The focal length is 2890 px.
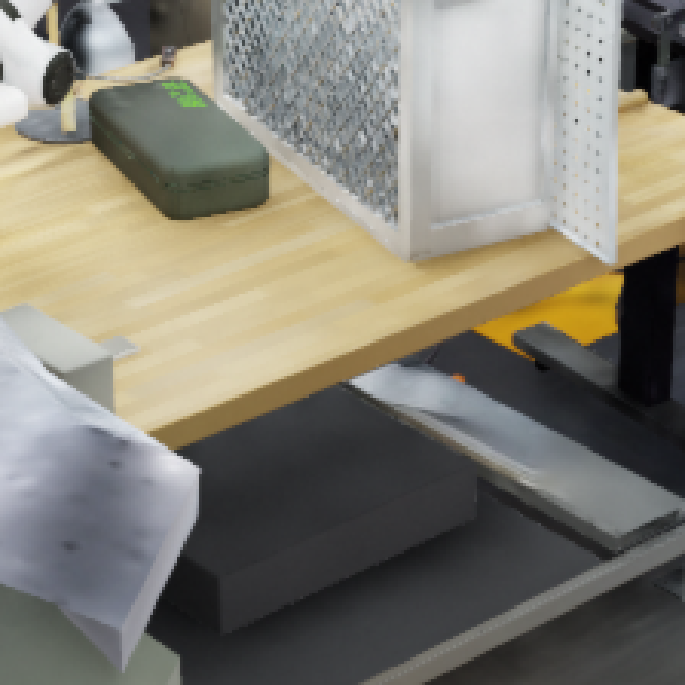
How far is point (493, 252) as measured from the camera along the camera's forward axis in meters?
3.704

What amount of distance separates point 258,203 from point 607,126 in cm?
50.3

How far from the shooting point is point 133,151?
12.630ft

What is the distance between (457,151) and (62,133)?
0.664 metres

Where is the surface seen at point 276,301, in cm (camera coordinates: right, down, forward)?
(-8.2, -5.1, 358.4)

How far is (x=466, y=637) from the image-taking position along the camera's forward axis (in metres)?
3.971

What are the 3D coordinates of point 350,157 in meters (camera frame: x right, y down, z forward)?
(0.010, -0.252, 3.936)

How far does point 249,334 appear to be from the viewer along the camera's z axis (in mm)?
3504

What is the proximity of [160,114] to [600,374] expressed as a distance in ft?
3.904

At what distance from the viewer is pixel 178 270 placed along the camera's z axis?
366.3 cm

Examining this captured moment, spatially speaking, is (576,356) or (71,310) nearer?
(71,310)

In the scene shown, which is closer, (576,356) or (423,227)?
(423,227)

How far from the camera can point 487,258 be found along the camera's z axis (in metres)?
3.688

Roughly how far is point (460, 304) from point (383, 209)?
0.208 meters

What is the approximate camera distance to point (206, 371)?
3.421 m

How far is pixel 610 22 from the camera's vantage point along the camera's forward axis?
3.530 m

